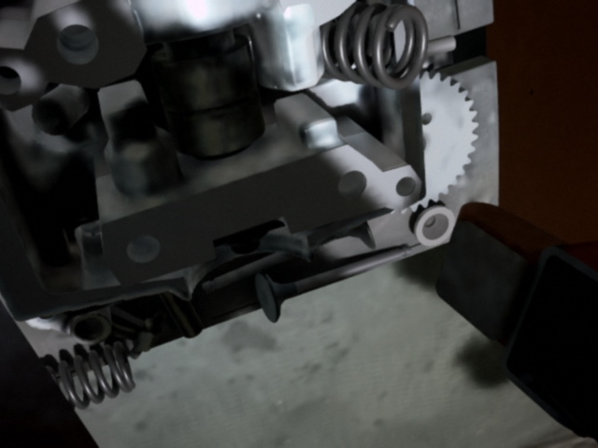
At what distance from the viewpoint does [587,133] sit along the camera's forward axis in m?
0.40

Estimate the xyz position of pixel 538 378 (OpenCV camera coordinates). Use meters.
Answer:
(0.055, 0.036, 0.144)

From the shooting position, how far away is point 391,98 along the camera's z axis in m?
0.20

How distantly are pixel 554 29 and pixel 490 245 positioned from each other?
0.31 meters

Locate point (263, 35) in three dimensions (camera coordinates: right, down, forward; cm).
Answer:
(-0.8, -4.4, 14.6)

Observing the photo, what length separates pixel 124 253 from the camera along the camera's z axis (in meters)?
0.15

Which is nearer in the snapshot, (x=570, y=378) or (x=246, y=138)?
(x=570, y=378)

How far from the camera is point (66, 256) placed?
19.9 cm

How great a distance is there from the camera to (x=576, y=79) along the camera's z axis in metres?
0.40

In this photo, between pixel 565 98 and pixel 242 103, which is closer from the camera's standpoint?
pixel 242 103

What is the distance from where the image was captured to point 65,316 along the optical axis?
0.25 metres

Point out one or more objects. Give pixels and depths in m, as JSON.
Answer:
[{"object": "dark valve spring", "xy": [416, 21], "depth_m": 0.175}, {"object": "engine valve", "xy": [271, 308], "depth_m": 0.280}]

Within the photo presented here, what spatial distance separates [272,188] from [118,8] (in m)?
0.06

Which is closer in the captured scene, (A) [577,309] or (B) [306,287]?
(A) [577,309]

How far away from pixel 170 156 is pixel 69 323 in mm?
126

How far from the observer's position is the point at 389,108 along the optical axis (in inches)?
7.95

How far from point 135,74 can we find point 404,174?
81 millimetres

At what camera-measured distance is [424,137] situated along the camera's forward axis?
28.1 centimetres
